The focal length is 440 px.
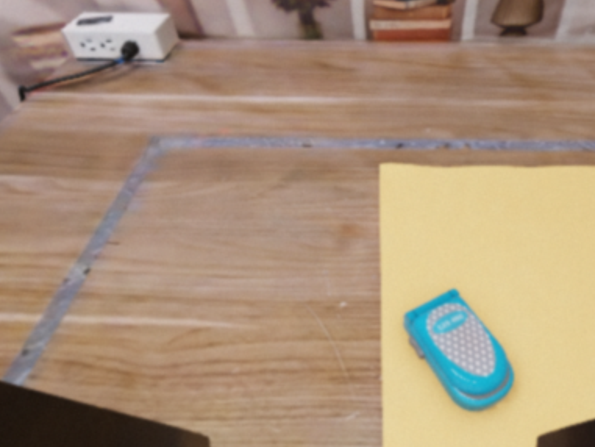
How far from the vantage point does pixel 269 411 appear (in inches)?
13.03

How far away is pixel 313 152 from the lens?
1.733ft

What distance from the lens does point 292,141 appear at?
21.54 inches

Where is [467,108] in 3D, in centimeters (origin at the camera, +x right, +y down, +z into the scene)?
(22.9, -15.4, 55.3)

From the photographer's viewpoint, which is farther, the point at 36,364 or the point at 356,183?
the point at 356,183

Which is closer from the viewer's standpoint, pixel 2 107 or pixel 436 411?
pixel 436 411

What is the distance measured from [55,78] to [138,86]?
0.390 feet

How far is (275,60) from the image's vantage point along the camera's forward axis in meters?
0.690

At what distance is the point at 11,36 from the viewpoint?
0.771 meters

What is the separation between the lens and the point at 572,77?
576 millimetres

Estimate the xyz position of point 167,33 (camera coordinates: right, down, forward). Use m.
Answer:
(-0.192, -0.293, 0.720)

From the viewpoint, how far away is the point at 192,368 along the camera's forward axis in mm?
365

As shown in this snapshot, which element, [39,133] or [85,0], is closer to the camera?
[39,133]

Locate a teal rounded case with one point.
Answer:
(477, 358)

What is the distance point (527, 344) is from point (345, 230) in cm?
19.8

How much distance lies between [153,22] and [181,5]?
0.050m

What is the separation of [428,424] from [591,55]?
62.7 centimetres

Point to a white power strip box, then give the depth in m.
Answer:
[91, 28], 0.704 m

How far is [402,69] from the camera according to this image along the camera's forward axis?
2.087 ft
